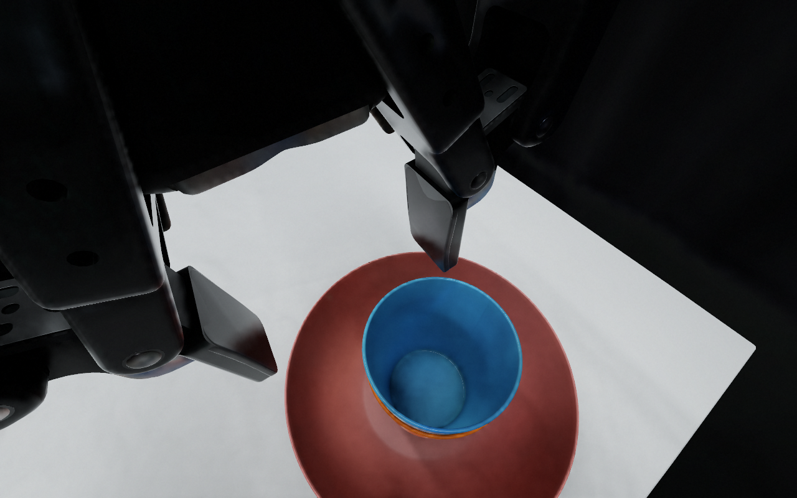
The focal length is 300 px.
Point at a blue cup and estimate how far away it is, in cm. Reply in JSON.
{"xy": [457, 370], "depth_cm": 21.6}
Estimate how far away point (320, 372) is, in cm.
21.0
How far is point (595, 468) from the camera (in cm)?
20.1
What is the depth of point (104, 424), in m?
0.214
